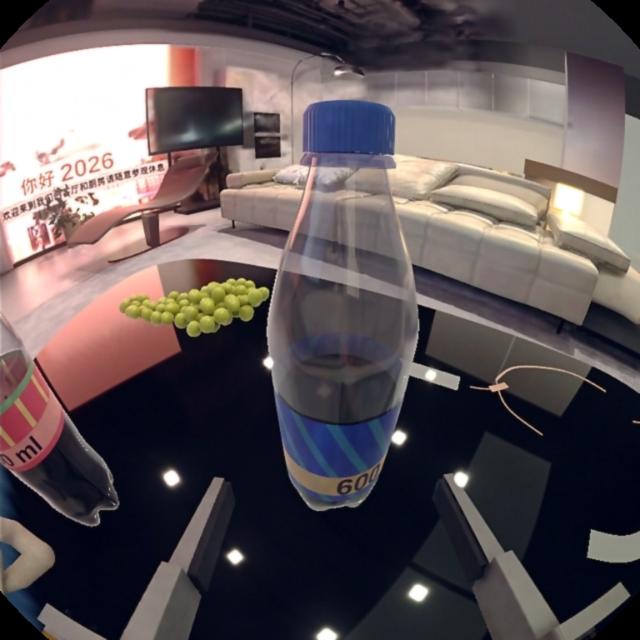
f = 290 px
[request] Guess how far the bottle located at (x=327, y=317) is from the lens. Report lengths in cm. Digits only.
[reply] 8.8
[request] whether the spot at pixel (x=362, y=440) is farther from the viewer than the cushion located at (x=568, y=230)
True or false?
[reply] False.
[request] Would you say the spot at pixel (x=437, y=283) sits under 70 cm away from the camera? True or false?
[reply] False.
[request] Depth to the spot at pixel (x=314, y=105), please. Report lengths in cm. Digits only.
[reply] 6.9
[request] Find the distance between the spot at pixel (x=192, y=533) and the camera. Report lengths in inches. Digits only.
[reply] 2.7
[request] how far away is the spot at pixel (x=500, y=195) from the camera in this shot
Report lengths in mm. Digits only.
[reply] 1439
